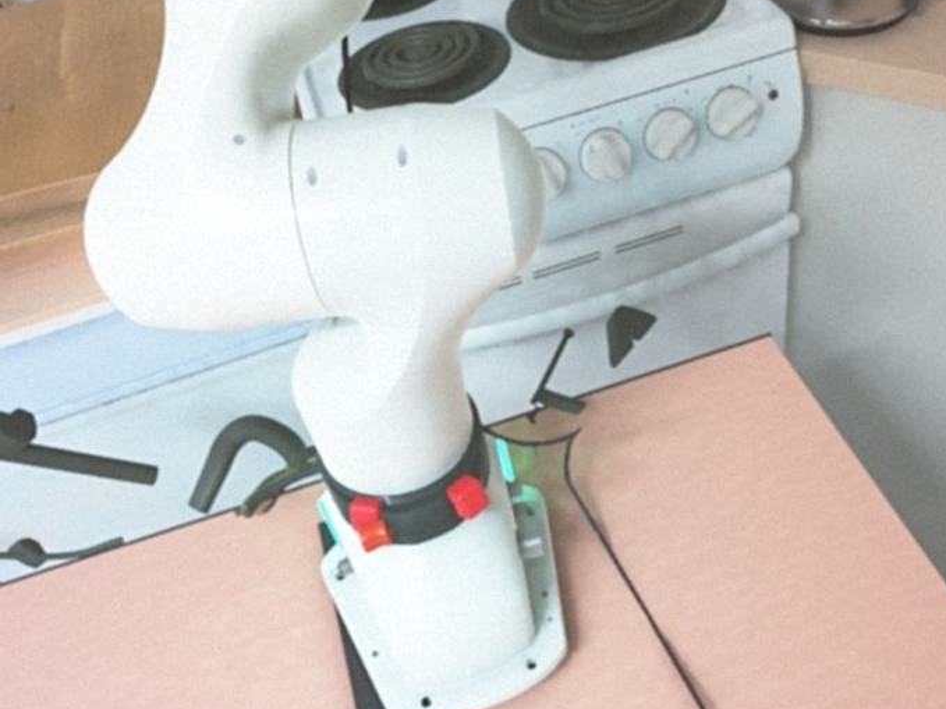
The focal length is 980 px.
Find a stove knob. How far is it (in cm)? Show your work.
Location: (732, 123)
Edges: (713, 132), (750, 94)
Size in pixels = sqrt((750 - 713)^2 + (132 - 94)^2) = 53 px
Real size: about 5.3 cm
Distance = focal length * real size / size in pixels = 980 * 5.3 / 53 = 98.0 cm
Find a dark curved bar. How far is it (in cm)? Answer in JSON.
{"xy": [277, 435], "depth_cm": 83.4}
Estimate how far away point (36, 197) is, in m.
0.995
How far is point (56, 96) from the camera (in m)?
1.104
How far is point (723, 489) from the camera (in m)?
0.828
